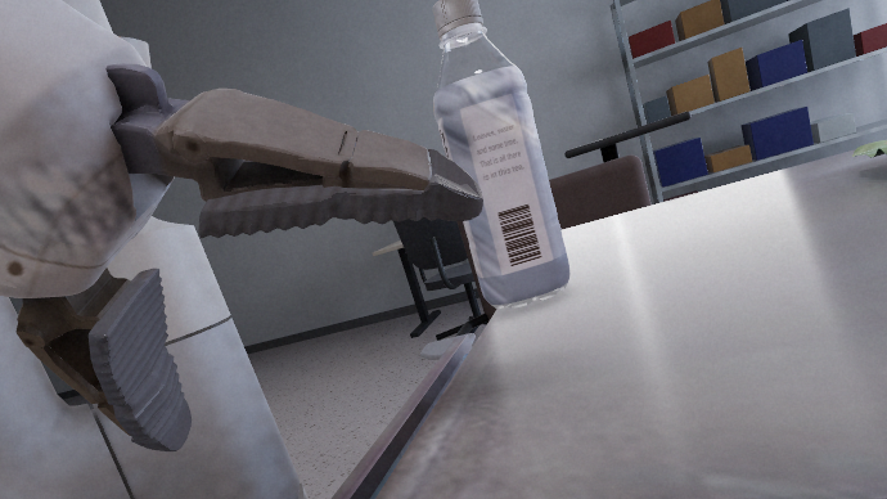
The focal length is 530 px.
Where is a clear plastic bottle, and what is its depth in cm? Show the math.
Pixel: (507, 246)
Opposite edges: (462, 25), (529, 303)
Apparent span = √((529 − 462)² + (303 − 25)²) = 286 px
True span ≈ 18.2 cm
Depth = focal length × true span / apparent span = 530 × 18.2 / 286 = 33.7 cm
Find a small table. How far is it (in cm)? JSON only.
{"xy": [606, 148], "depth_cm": 128.6}
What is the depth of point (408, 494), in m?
0.17
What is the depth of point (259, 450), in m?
0.55
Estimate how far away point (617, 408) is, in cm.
18.3
